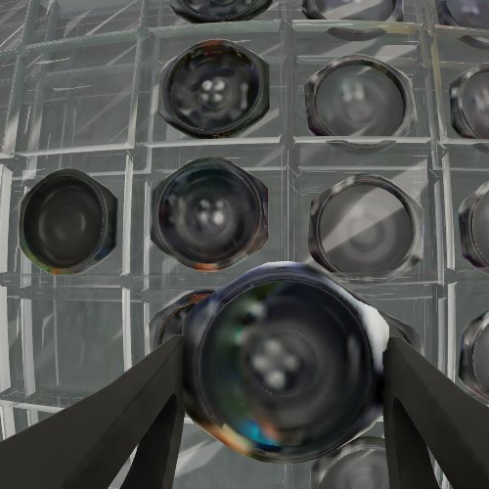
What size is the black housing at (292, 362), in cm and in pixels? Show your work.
Actual span ≈ 4.8 cm
Edge pixels: (183, 362), (386, 362)
Span in the image = 386 - 183 = 203 px
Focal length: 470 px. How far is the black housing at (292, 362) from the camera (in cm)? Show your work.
Depth = focal length * actual span / span in the image = 470 * 4.8 / 203 = 11.1 cm
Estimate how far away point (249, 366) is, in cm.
11.5
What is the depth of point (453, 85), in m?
0.216
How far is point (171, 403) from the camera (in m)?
0.101
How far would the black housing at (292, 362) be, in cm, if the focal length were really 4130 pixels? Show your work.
Depth = focal length * actual span / span in the image = 4130 * 4.8 / 203 = 97.7 cm
